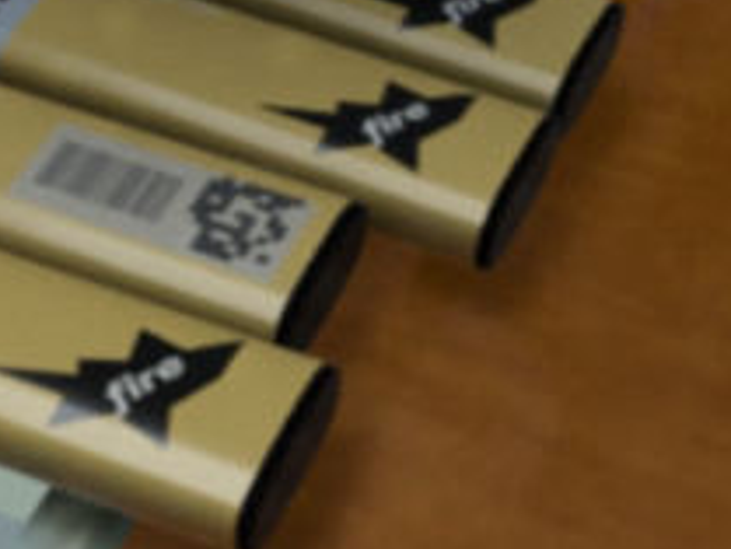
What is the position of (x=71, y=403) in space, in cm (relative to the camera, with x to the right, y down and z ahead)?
(-3.1, 1.4, 19.5)

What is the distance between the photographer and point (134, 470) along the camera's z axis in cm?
19.1

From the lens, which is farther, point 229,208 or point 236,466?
point 229,208

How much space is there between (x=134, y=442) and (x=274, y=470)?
1.5 centimetres

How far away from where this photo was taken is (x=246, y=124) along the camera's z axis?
22.7cm

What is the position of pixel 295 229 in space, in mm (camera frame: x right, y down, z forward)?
(-8, -5, 214)

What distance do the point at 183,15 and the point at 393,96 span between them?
31mm

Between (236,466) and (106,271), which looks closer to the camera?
(236,466)

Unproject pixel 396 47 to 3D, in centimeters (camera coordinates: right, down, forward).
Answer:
(0.4, -3.0, 24.1)

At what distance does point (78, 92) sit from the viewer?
23.2cm

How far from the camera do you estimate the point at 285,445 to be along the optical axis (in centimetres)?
19.2

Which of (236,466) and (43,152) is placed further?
(43,152)

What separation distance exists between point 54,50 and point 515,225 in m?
0.06

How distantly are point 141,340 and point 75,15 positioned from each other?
5.7 centimetres

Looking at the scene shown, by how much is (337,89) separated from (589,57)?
1.33 inches

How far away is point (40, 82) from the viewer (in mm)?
234

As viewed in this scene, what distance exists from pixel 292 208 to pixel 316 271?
0.035 feet

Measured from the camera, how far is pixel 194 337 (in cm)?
20.2

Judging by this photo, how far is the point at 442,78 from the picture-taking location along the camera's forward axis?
0.24 meters

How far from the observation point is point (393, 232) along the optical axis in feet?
0.73

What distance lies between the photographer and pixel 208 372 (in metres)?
0.20
